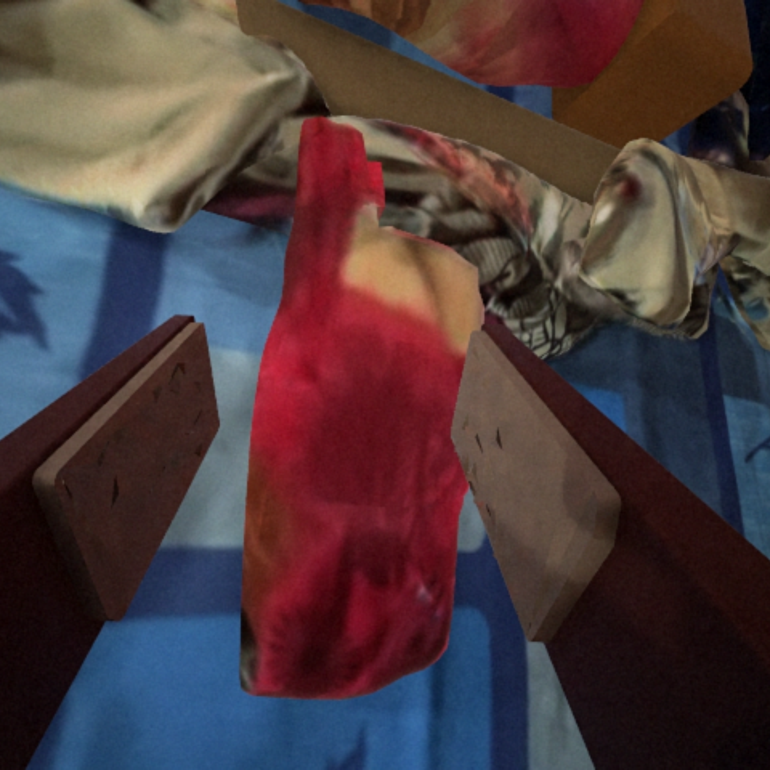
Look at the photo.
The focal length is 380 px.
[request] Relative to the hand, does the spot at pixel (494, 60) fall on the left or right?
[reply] Right, that's it.
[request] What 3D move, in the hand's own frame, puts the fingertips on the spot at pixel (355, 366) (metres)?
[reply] Go 0.005 metres to the right, 0.024 metres down and 0.055 metres forward.
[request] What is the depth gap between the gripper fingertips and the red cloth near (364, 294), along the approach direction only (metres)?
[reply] Around 0.064 metres forward.
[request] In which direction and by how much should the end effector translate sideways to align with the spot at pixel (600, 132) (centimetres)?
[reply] 18.8 centimetres to the right.
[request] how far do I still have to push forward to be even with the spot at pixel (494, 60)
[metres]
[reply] 0.215 metres forward.
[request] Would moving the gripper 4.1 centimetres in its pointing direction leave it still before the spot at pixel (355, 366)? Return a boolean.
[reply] true
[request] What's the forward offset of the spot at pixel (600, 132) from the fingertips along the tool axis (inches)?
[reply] Around 11.3 inches forward.
